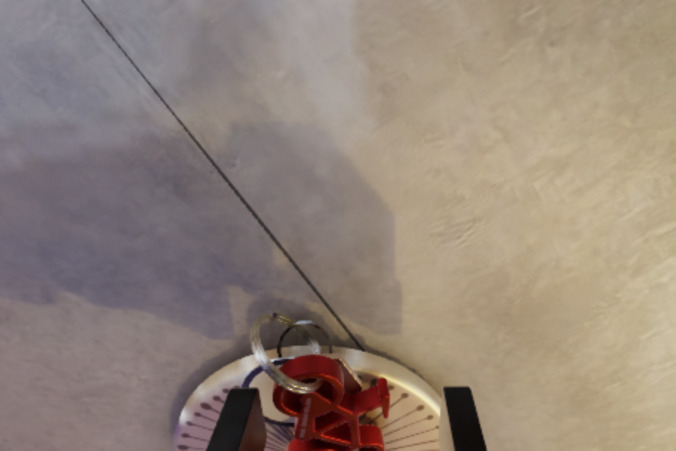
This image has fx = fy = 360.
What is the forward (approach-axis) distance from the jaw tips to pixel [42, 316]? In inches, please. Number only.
0.8

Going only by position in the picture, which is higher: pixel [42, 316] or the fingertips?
pixel [42, 316]

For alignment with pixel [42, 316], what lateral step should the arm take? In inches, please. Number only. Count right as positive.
-3.9

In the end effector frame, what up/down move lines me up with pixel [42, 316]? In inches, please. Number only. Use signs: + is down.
-0.4

